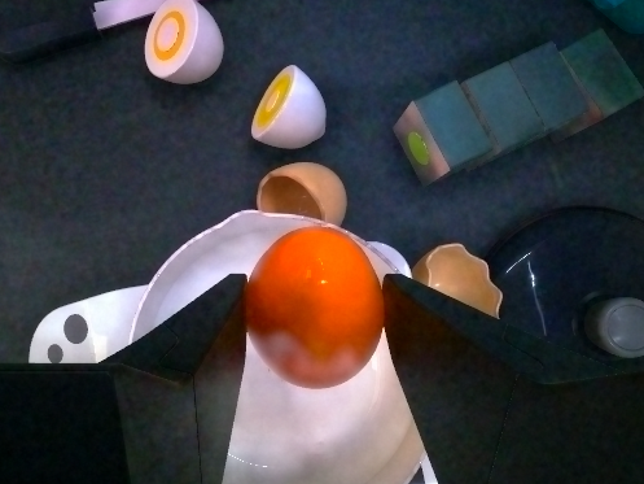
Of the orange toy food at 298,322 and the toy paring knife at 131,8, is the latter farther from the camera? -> yes
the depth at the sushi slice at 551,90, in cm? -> 21.7
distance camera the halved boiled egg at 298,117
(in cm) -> 20.9
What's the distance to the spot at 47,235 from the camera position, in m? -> 0.223
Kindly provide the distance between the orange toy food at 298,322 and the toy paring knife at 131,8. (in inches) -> 8.8
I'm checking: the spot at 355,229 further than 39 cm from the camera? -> no
